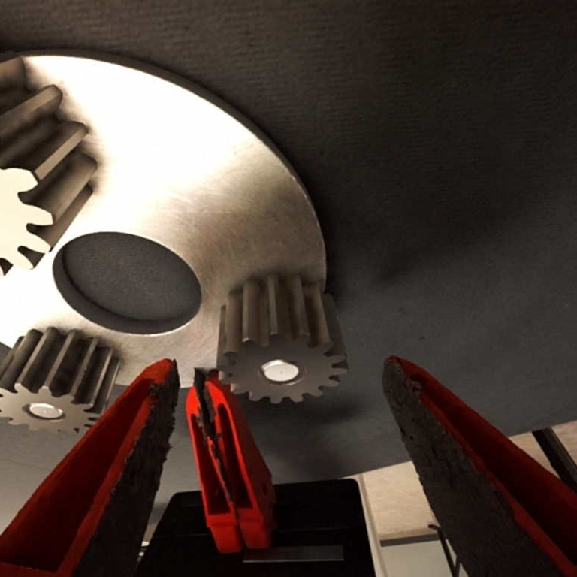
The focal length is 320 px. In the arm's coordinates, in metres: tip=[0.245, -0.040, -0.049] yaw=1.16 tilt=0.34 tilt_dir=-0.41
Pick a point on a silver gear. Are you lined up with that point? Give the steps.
Silver gear: pixel (62, 376)
Spot straight below the gripper: (275, 306)
Error right in the picture ≈ -0.080 m
Error up in the picture ≈ -0.017 m
Picture right, in the arm's axes = (cos(yaw), sin(yaw)) = (cos(1.16), sin(1.16)) = (0.399, 0.917)
Picture up, in the arm's axes = (-sin(yaw), cos(yaw)) = (-0.917, 0.399)
Move = error right · picture right + error up · picture up = -0.080 · (0.399, 0.917) + (-0.017) · (-0.917, 0.399) = (-0.016, -0.080) m
Target = tip + move = (0.245, -0.040) + (-0.016, -0.080) = (0.229, -0.120) m
Length of the move = √((-0.016)² + (-0.080)²) = 0.082 m
Lined up (within 0.02 m)? 0.082 ≥ 0.02, so no
